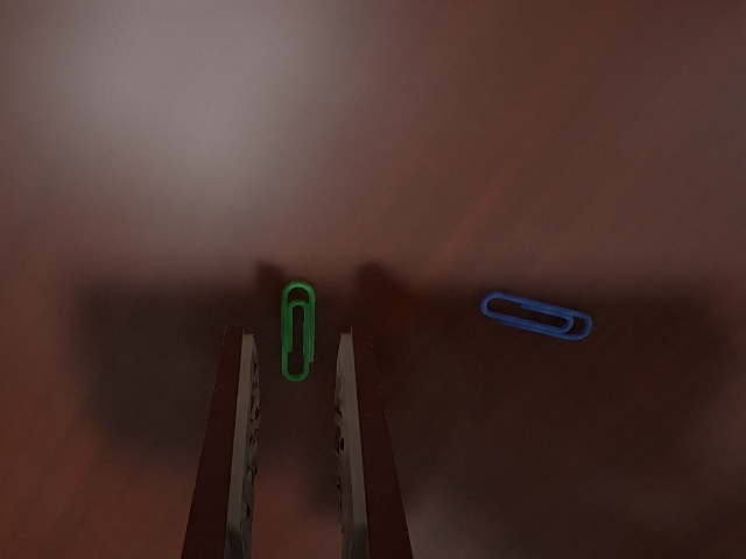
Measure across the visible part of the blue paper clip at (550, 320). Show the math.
True span ≈ 2.8 cm
Opposite edges: (481, 303), (590, 330)
Apparent span = √((590 − 481)² + (330 − 303)²) = 112 px
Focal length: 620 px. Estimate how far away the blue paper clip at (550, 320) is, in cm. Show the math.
Depth = focal length × true span / apparent span = 620 × 2.8 / 112 = 15.5 cm
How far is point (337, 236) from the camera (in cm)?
13.9
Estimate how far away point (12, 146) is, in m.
0.129
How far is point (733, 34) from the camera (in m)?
0.119
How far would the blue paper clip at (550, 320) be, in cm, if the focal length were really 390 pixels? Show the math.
Depth = focal length × true span / apparent span = 390 × 2.8 / 112 = 9.8 cm
